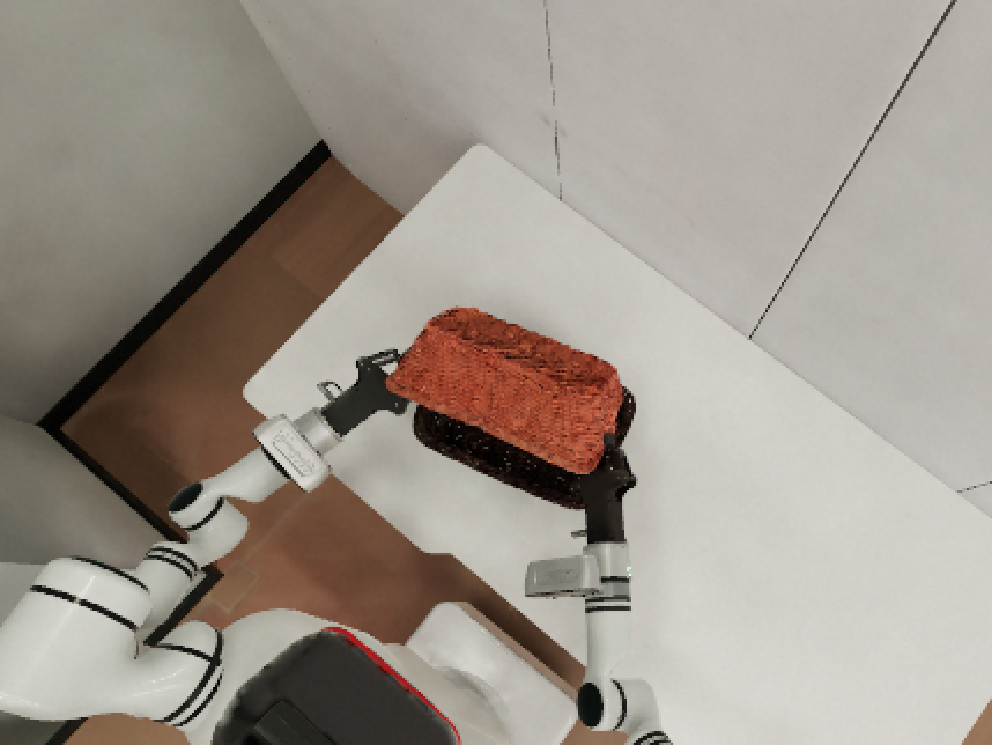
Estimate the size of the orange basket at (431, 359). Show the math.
Physical size ~ 29.2 cm
Edge pixels: (414, 338), (614, 427)
Size in the image = sqrt((614 - 414)**2 + (427 - 338)**2) = 219 px
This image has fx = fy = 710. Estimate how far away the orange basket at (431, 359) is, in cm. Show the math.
Distance from the camera = focal length * physical size / size in the image = 710 * 29.2 / 219 = 94.7 cm
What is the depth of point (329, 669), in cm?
49.8
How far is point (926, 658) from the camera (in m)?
1.063
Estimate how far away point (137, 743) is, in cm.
173.8
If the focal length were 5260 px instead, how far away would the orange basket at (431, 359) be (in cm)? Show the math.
Distance from the camera = focal length * physical size / size in the image = 5260 * 29.2 / 219 = 701.3 cm
